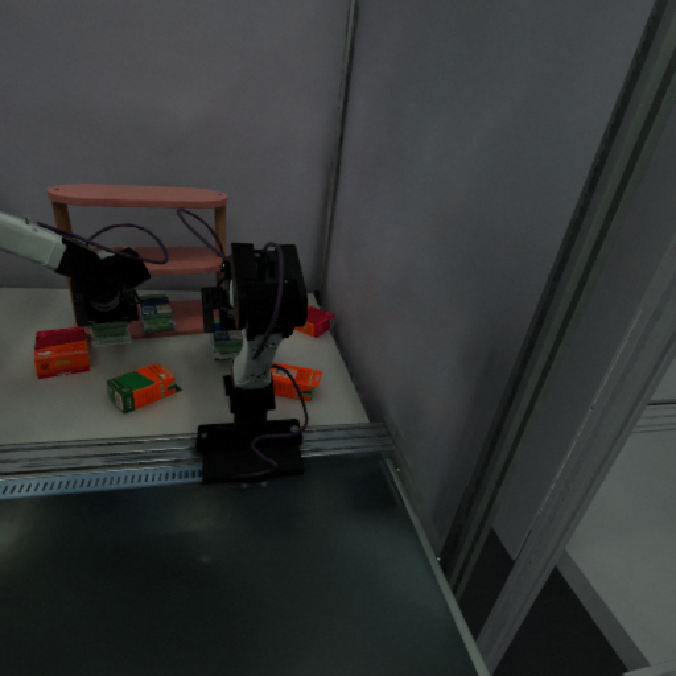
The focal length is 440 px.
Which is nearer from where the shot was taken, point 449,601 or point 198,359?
point 449,601

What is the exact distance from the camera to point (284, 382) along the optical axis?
98.5 centimetres

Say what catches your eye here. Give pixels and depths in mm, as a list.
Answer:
- pink shelf (75, 190): 1009 mm

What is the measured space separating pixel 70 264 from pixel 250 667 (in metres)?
0.671

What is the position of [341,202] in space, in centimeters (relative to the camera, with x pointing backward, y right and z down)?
(-134.9, 1.0, -41.7)

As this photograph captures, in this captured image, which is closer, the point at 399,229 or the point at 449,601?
the point at 449,601

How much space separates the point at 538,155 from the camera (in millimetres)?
500

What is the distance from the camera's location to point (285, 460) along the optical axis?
80.8 centimetres

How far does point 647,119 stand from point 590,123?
0.176 feet

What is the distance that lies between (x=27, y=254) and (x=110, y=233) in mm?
665

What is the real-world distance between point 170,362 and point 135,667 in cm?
67.3

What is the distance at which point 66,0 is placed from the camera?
3.477 feet

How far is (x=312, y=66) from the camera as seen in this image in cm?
124.6

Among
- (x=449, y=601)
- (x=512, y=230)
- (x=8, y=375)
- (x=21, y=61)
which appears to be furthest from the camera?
(x=21, y=61)

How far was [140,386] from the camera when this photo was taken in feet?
2.974

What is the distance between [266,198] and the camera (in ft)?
4.550

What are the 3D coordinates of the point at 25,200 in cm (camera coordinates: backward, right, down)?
(-123.6, -88.1, -38.9)

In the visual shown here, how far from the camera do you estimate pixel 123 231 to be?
1328 mm
